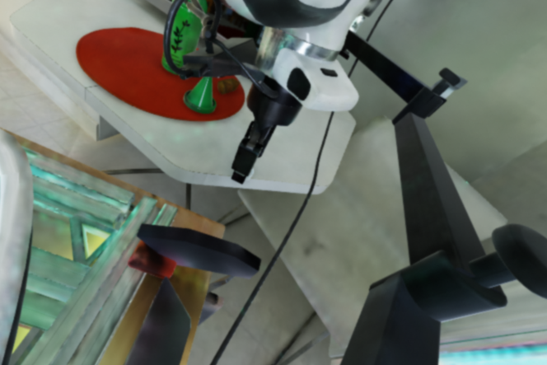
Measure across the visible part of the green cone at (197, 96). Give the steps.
Physical size ≈ 6.0 cm
Edges: (183, 99), (212, 94)
Apparent size = sqrt((212 - 183)^2 + (99 - 94)^2) = 29 px
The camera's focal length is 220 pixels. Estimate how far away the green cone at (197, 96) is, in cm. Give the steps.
Depth = focal length * physical size / apparent size = 220 * 6.0 / 29 = 45.5 cm
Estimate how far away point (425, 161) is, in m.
0.164
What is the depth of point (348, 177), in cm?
88.9
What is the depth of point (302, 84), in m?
0.212
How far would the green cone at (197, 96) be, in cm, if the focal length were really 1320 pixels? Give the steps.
Depth = focal length * physical size / apparent size = 1320 * 6.0 / 29 = 273.1 cm
